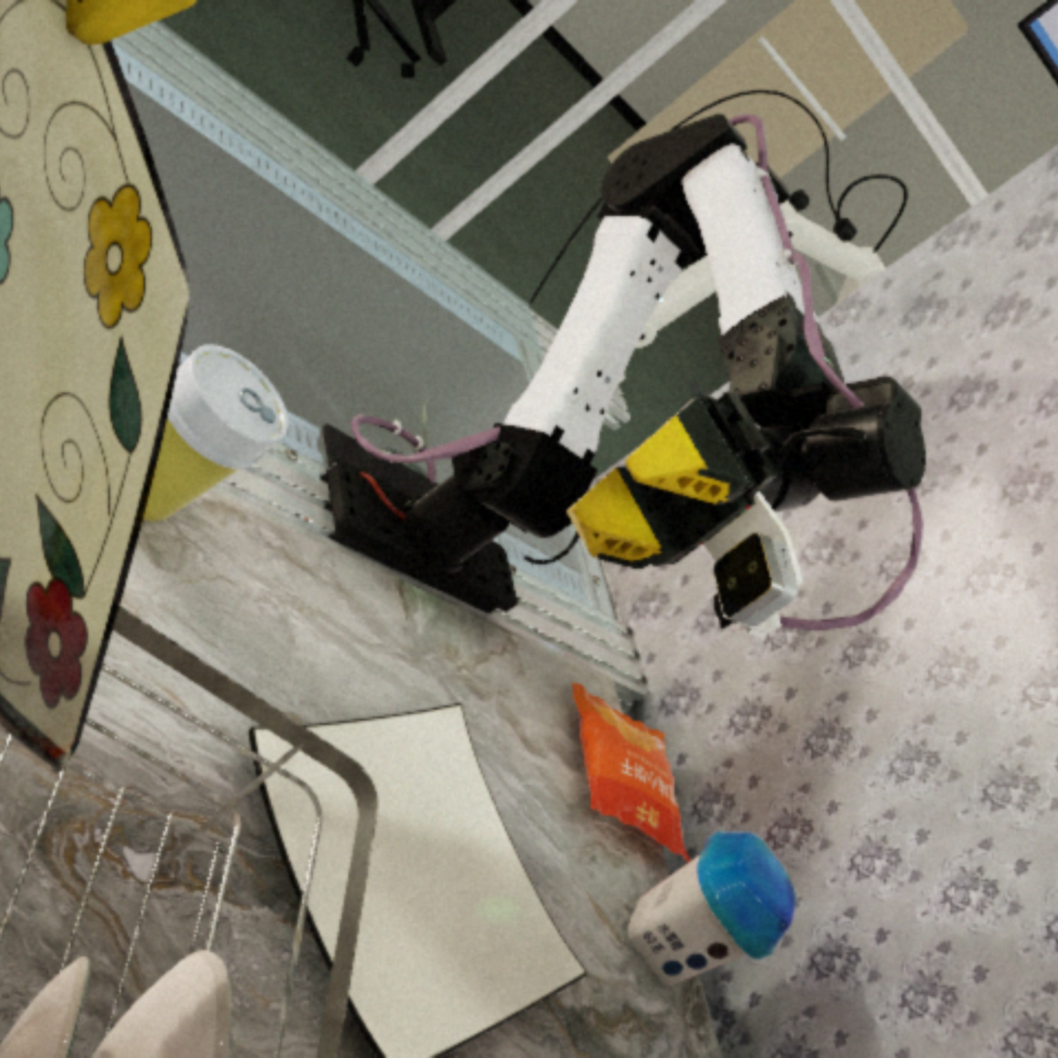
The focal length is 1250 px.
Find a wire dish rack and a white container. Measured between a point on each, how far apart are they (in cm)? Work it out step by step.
Wire dish rack: pixel (336, 1012), depth ~ 54.9 cm
White container: pixel (697, 946), depth ~ 95.5 cm
Difference in the image plane ~ 20.2 cm
Depth difference = 95.5 - 54.9 = 40.6 cm
Straight-line distance = sqrt(difference in the image plane**2 + depth difference**2) = sqrt(20.2**2 + 40.6**2) = 45.3 cm
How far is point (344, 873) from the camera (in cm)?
74.7
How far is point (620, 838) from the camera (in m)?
1.049
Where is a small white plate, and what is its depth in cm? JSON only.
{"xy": [58, 1001], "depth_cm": 39.0}
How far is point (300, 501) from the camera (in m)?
0.948
